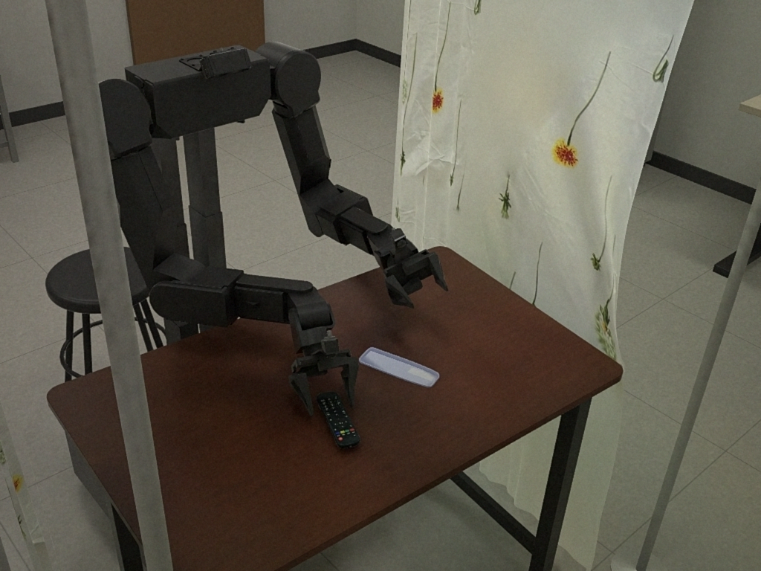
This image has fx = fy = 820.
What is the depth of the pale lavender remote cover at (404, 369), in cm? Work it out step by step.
True span ≈ 16.3 cm
Edge pixels: (362, 354), (436, 381)
Apparent span = √((436 − 362)² + (381 − 354)²) = 79 px
Depth = focal length × true span ÷ apparent span = 820 × 16.3 ÷ 79 = 169.2 cm
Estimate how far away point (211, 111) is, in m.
1.599
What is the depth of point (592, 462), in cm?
192.7
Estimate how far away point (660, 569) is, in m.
2.136
